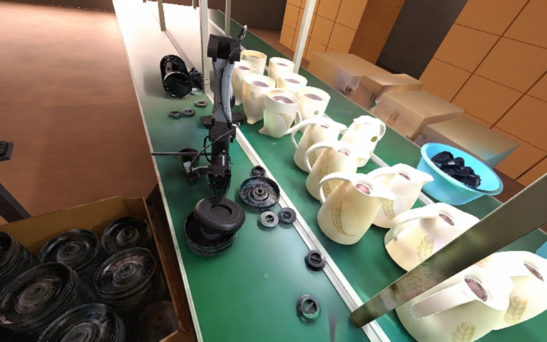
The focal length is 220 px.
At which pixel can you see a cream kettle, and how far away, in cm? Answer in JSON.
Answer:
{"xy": [349, 215], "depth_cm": 59.0}

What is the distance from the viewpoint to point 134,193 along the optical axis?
1513 mm

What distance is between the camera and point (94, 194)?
1.451m

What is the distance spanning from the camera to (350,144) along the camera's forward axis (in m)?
0.727

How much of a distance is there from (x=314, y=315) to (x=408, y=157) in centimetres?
95.2

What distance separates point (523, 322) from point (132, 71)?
1.894 meters

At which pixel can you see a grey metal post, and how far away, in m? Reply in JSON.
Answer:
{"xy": [488, 232], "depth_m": 0.252}

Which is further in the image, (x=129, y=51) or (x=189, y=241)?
(x=129, y=51)

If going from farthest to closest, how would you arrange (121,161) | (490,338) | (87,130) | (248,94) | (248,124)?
(87,130) → (121,161) → (248,124) → (248,94) → (490,338)

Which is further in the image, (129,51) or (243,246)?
(129,51)

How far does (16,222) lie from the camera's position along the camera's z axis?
0.588 m

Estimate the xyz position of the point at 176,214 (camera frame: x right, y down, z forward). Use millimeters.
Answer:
(-281, 125, 636)

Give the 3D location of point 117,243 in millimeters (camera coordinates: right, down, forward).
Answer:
(-492, 228, 690)

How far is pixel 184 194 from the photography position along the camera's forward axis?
69.3 centimetres

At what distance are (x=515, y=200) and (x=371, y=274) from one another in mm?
469

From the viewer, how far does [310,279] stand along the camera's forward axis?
1.867ft

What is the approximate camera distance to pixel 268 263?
0.579 metres

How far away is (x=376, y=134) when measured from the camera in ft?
2.876

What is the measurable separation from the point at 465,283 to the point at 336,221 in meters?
0.286
